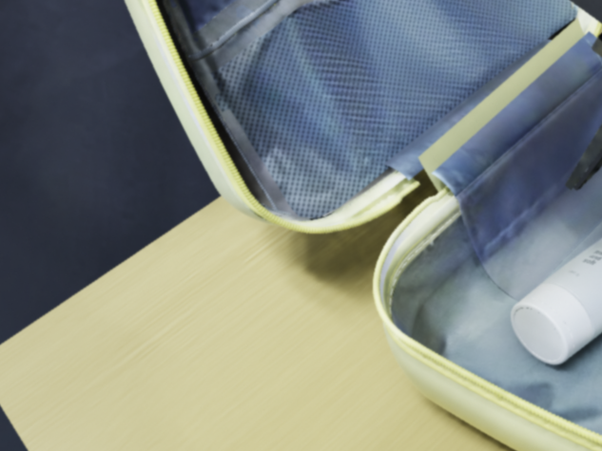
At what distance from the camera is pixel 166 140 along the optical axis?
3.348 feet

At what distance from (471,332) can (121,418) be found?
0.209m

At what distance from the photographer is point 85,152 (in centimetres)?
98.8

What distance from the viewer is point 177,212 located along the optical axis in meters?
1.096

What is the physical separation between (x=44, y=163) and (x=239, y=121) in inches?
24.28

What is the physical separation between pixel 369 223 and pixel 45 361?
0.230 m

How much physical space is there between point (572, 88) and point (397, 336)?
0.694 ft

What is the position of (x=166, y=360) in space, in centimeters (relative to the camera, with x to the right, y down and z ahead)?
(-8.2, 8.3, 48.6)

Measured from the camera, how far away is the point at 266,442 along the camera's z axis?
0.421 metres

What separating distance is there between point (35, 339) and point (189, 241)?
0.121 m

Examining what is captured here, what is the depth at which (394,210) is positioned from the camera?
1.744 feet

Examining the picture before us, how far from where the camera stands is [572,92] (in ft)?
1.498

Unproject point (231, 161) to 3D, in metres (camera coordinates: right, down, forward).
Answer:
(-0.033, -0.031, 0.374)

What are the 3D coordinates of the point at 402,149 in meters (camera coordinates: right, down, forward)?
(0.061, -0.045, 0.450)

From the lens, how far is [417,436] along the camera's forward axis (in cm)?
39.7

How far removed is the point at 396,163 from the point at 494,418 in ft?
0.544

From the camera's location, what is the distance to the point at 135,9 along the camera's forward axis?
38.2cm

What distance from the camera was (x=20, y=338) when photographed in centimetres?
53.9
